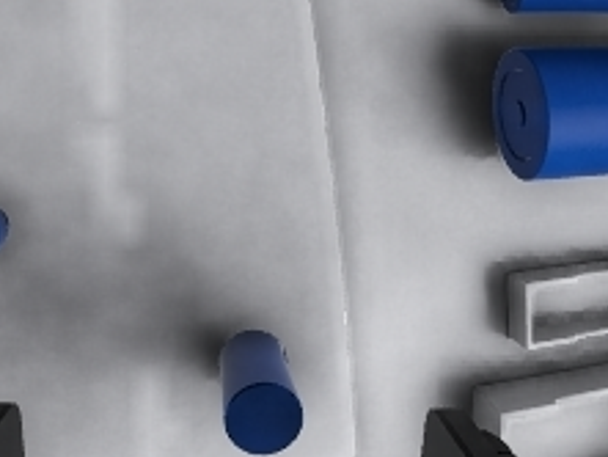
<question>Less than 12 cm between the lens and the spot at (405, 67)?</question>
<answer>No</answer>
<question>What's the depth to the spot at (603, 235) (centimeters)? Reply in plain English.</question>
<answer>In camera coordinates, the spot at (603, 235) has a depth of 19.9 cm.</answer>
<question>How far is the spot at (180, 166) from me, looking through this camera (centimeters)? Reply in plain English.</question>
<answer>The range from the camera to the spot at (180, 166) is 16.7 cm.</answer>
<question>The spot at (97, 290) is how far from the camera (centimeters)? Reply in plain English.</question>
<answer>The depth of the spot at (97, 290) is 16.8 cm.</answer>
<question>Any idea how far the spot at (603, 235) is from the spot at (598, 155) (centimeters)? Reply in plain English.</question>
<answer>From the spot at (603, 235) to the spot at (598, 155) it is 4.3 cm.</answer>
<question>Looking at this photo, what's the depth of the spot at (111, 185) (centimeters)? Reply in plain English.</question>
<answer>The distance between the lens and the spot at (111, 185) is 16.5 cm.</answer>
